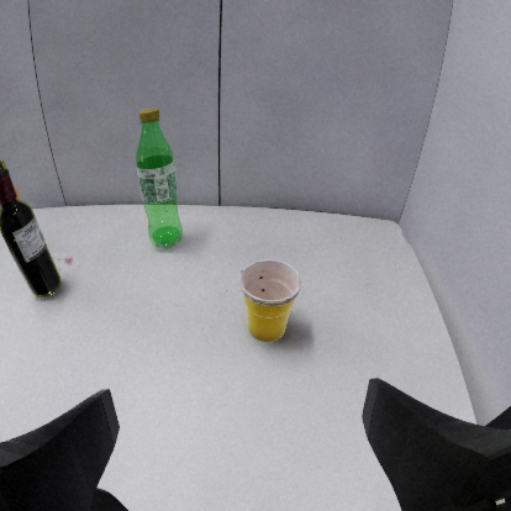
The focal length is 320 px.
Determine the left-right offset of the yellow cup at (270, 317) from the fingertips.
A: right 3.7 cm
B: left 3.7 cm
A: right 3.7 cm
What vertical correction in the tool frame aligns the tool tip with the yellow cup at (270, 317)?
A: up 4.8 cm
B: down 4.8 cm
B: down 4.8 cm
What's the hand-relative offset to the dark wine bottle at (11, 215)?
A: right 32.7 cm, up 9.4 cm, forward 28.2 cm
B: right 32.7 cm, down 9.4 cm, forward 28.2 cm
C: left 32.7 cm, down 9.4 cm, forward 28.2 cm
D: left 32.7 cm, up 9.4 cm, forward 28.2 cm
D: left 32.7 cm, up 9.4 cm, forward 28.2 cm
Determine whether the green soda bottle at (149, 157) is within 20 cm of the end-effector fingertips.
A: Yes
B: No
B: No
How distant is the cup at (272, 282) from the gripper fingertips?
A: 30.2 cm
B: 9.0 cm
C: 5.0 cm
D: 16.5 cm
A: 30.2 cm
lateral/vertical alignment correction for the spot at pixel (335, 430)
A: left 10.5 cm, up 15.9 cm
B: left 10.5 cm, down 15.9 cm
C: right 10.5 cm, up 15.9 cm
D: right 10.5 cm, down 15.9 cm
D: right 10.5 cm, down 15.9 cm
